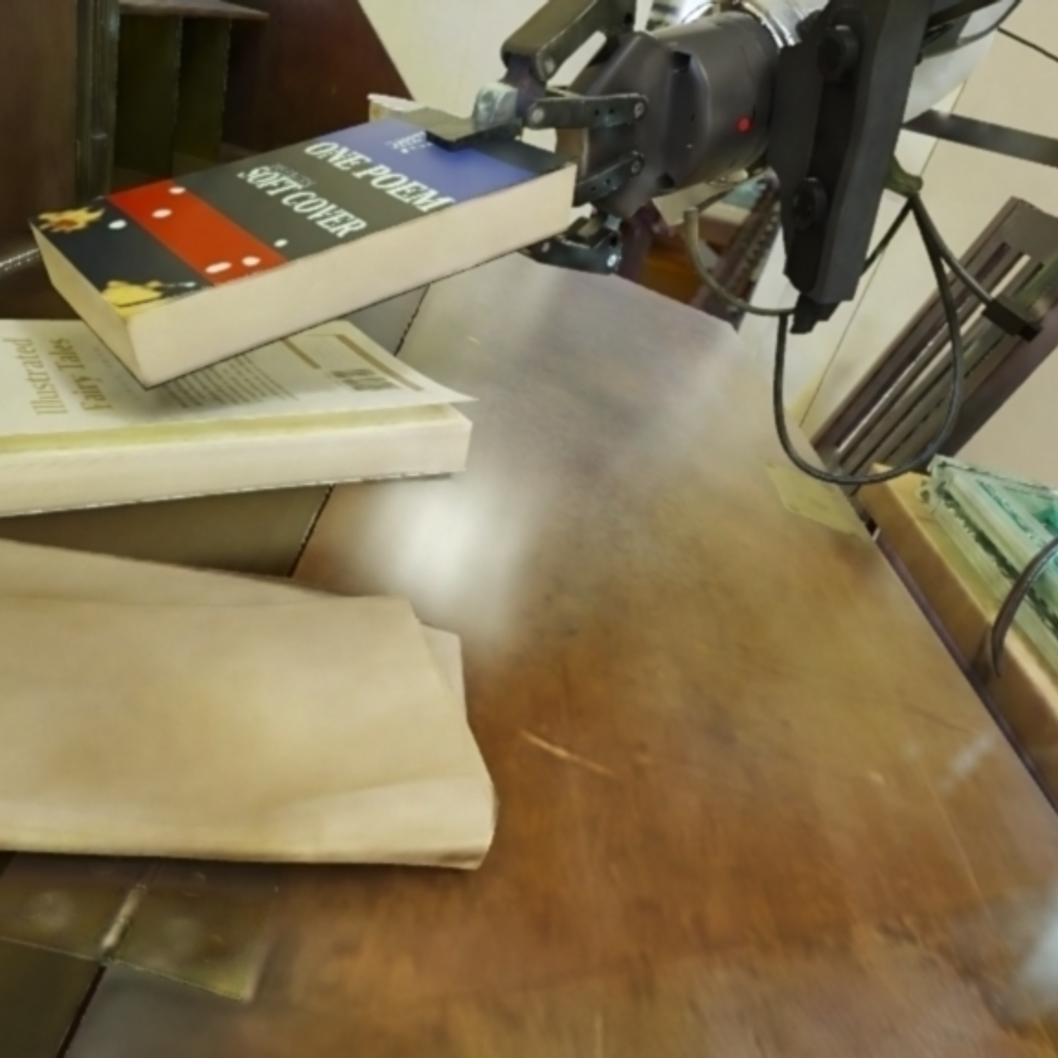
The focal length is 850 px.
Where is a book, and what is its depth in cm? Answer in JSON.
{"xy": [256, 261], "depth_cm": 29.1}
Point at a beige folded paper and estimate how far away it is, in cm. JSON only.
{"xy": [360, 733], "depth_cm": 22.4}
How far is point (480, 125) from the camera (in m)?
0.367
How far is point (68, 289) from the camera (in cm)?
32.6
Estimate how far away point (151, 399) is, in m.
0.333
